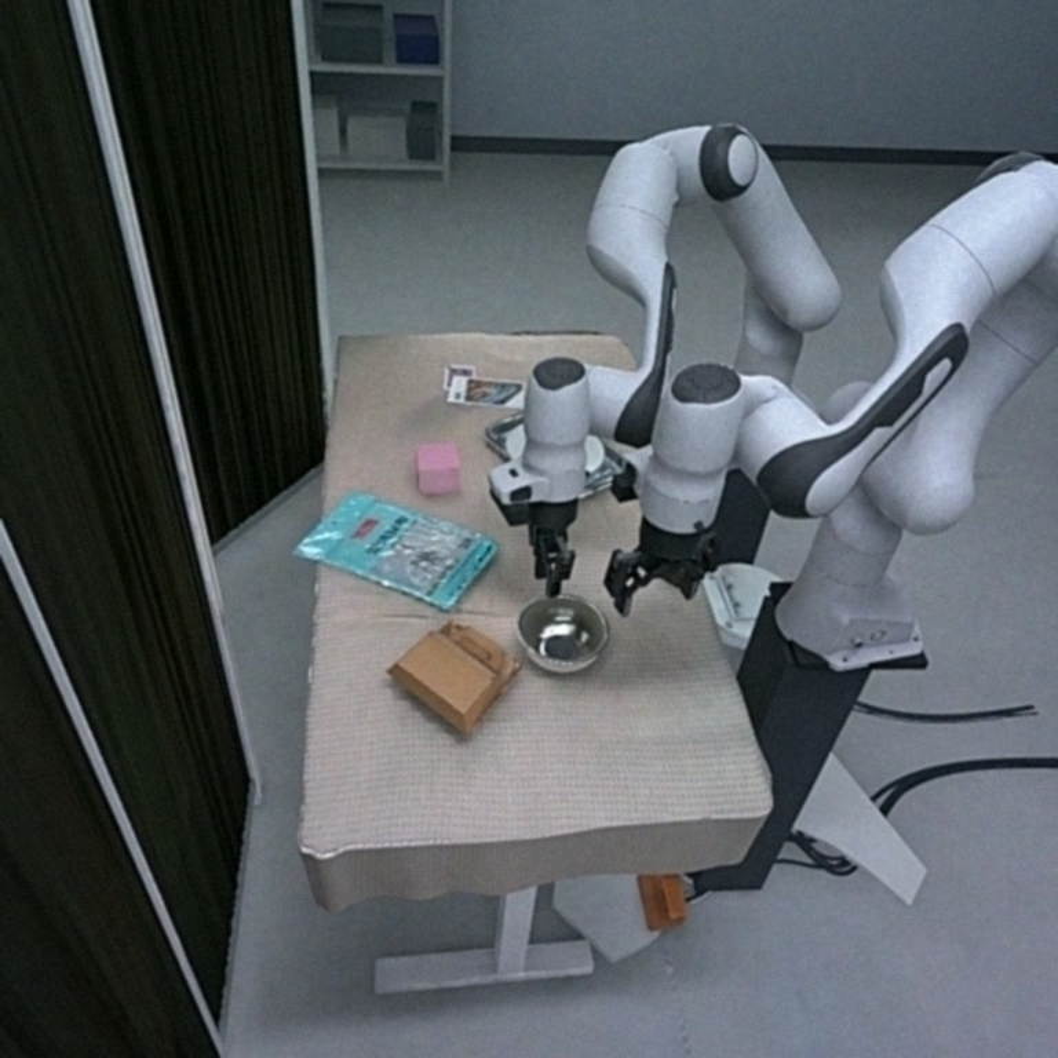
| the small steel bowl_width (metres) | 0.13 |
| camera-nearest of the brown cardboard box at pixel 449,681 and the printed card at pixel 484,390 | brown cardboard box |
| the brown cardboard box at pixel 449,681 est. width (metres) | 0.13 |
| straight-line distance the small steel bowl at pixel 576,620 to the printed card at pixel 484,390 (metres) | 0.65 |
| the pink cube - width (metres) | 0.08 |
